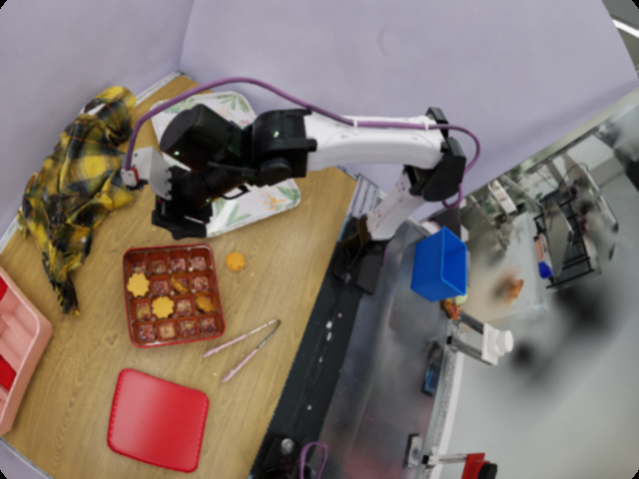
What's the camera depth reading for the brown compartment container at x=183, y=319 (cm)?
Answer:
I'd say 47.0 centimetres.
How far away does the spot at pixel x=342, y=52 sit from the point where this was shot (cm)?
Answer:
Approximately 57.8 centimetres.
In this image, which is closer: the red square box lid at x=137, y=428 or the blue parts bin at x=431, y=268?
Answer:
Should be the red square box lid.
What's the distance to the spot at pixel x=428, y=478 from the camera position (cm)?
Answer:
57.9 centimetres or so.
please estimate depth for the spot at pixel x=69, y=345
I need it in cm.
Answer:
33.6 centimetres, roughly.
